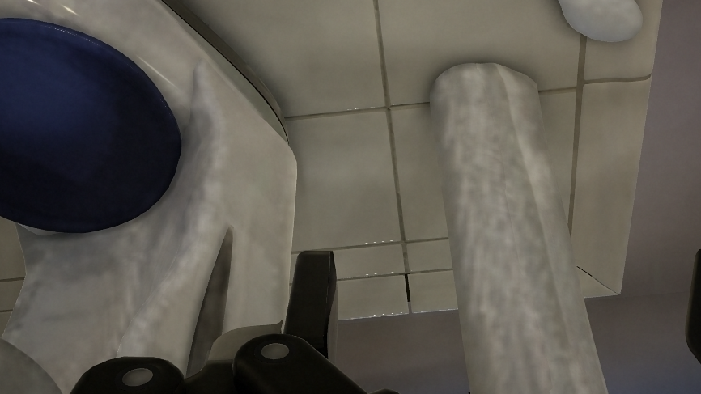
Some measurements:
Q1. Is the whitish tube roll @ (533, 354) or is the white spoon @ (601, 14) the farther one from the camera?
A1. The white spoon is farther.

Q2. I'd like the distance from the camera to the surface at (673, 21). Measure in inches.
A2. It's about 57.5 inches away.

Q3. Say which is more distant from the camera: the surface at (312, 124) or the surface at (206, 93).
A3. The surface at (312, 124) lies farther out.

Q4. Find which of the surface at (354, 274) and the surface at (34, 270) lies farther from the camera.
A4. Looks like the surface at (354, 274).

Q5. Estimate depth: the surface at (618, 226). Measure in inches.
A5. The camera is 20.9 inches from the surface at (618, 226).

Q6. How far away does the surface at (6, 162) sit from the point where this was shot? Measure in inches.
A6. Maybe 16.8 inches.

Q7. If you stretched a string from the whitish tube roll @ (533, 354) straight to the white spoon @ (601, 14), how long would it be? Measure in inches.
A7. I get 8.0 inches.

